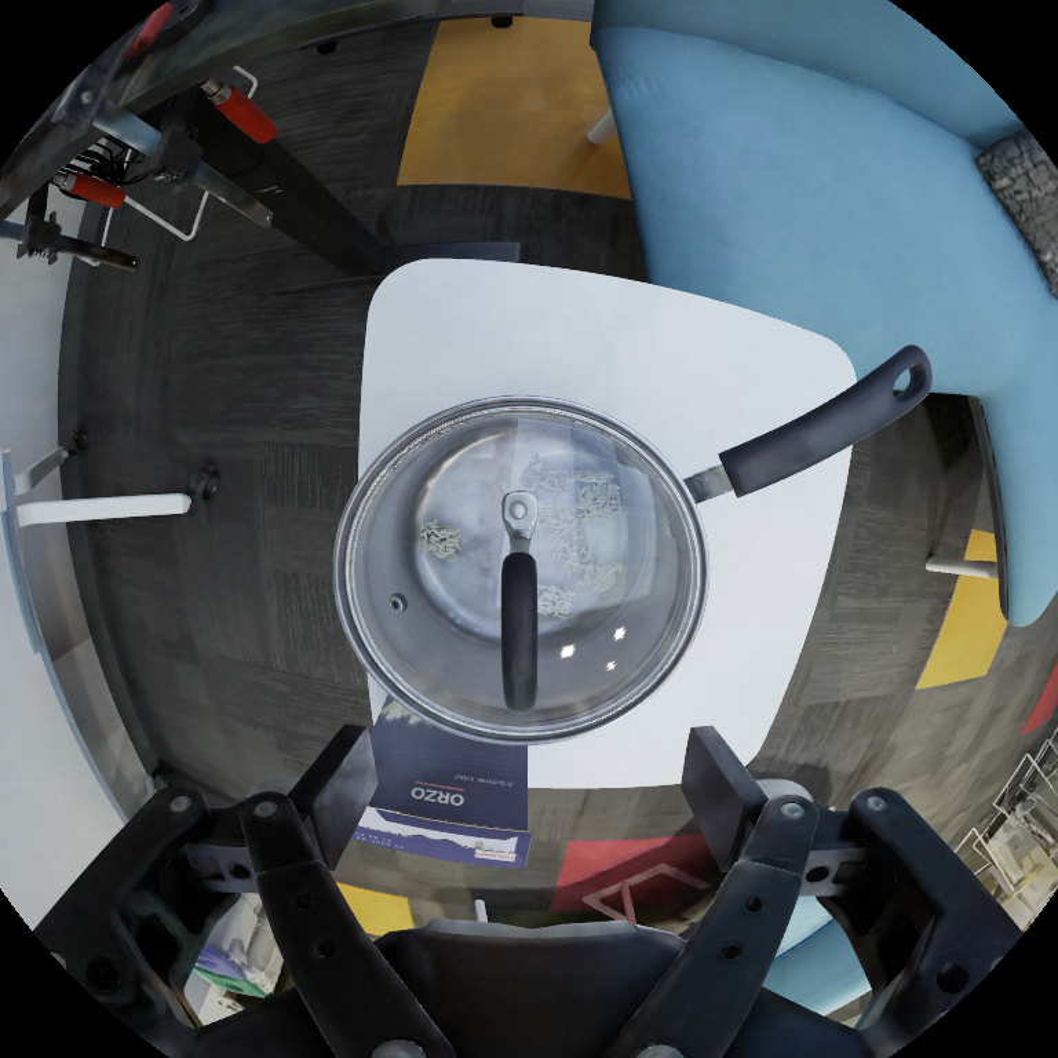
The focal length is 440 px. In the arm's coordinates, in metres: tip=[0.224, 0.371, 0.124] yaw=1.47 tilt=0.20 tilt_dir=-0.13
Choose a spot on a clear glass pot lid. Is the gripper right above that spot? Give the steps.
Clear glass pot lid: at (463, 571)
Going straight down, the gripper lands at: (530, 688)
Offset right in the picture ≈ -0.028 m
Offset up in the picture ≈ 0.027 m
Picture right, in the arm's axes = (cos(yaw), sin(yaw)) = (cos(1.47), sin(1.47)) = (0.101, 0.995)
Picture up, in the arm's axes = (-sin(yaw), cos(yaw)) = (-0.995, 0.101)
Move = offset right × picture right + offset up × picture up = -0.028 × (0.101, 0.995) + 0.027 × (-0.995, 0.101) = (-0.030, -0.025) m
Target = tip + move = (0.224, 0.371) + (-0.030, -0.025) = (0.194, 0.346) m
Distance to move = √((-0.030)² + (-0.025)²) = 0.039 m
Lined up (within 0.02 m)? 0.039 ≥ 0.02, so no
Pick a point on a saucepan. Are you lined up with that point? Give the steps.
Saucepan: at (835, 430)
Going straight down, the gripper lands at: (530, 688)
Offset right in the picture ≈ 0.133 m
Offset up in the picture ≈ 0.091 m
Picture right, in the arm's axes = (cos(yaw), sin(yaw)) = (cos(1.47), sin(1.47)) = (0.101, 0.995)
Picture up, in the arm's axes = (-sin(yaw), cos(yaw)) = (-0.995, 0.101)
Move = offset right × picture right + offset up × picture up = 0.133 × (0.101, 0.995) + 0.091 × (-0.995, 0.101) = (-0.077, 0.142) m
Target = tip + move = (0.224, 0.371) + (-0.077, 0.142) = (0.147, 0.513) m
Distance to move = √((-0.077)² + 0.142²) = 0.162 m
Lined up (within 0.02 m)? 0.162 ≥ 0.02, so no
